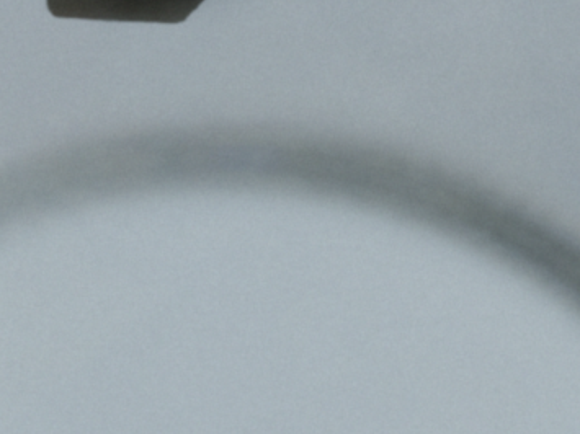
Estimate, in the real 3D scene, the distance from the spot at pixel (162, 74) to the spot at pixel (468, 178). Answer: 4.6cm
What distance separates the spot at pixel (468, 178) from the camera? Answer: 23.7cm
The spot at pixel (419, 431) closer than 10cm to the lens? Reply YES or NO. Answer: NO
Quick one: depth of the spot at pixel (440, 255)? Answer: 23.7cm
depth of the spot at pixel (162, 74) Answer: 23.5cm
